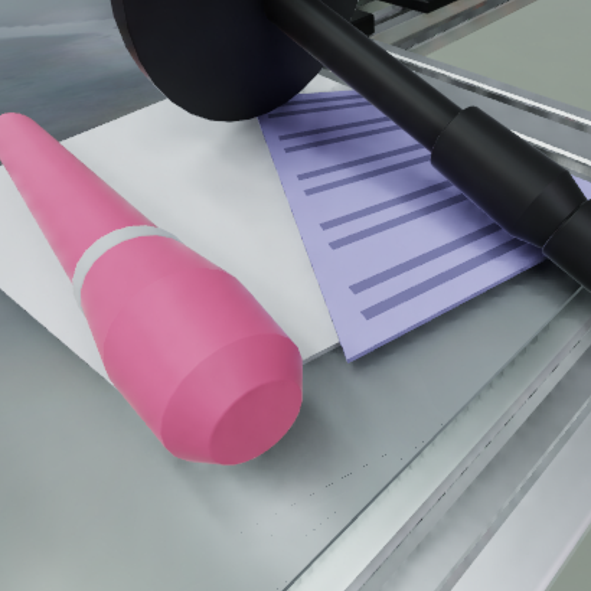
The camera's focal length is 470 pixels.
So how far away from us is the pink toy microphone located at column 224, row 362 in this picture, in inches? Tell me briefly. 3.6 inches, roughly.
Which is at a greater distance from the camera, the spot at column 408, row 186 or the spot at column 356, row 487? Tell me briefly. The spot at column 408, row 186 is further.
Find how much deeper the spot at column 39, row 16 is than the spot at column 460, row 90 in this image. In inches, please. Tell me briefly. Depth difference is 5.6 inches.
Could you estimate how far the spot at column 81, row 342 is from the camera, in inches? Tell me briefly. Close to 5.9 inches.
Quick one: depth of the spot at column 18, row 518, in inches? Tell me briefly. The spot at column 18, row 518 sits about 4.7 inches away.
Let me know the depth of the spot at column 98, row 147. In inches, please. Tell me briefly. Maybe 9.1 inches.
